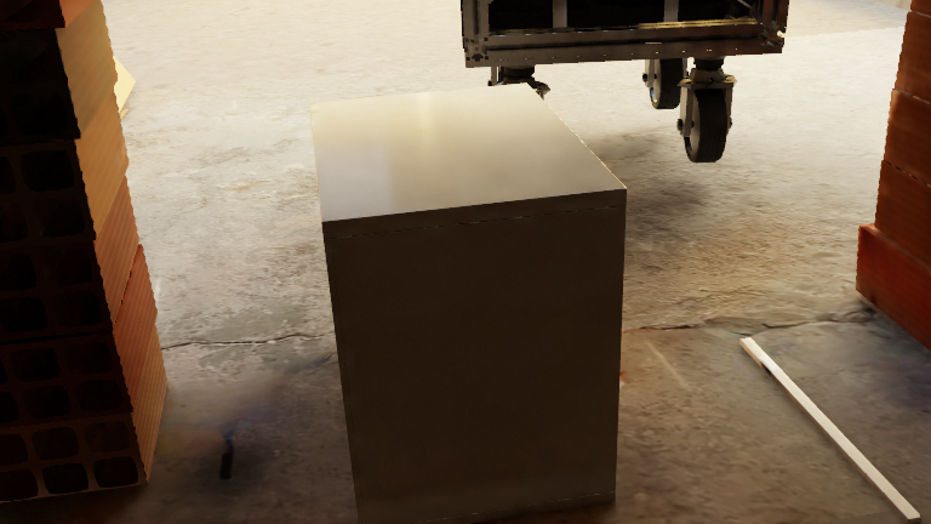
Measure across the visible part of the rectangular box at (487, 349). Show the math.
Real size ≈ 44.4 cm
Endpoints: (461, 88), (504, 517)
Apparent size = √((504 - 461)² + (517 - 88)²) = 431 px
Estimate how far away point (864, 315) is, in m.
1.184
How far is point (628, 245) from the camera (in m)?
1.408
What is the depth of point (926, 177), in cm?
107.5
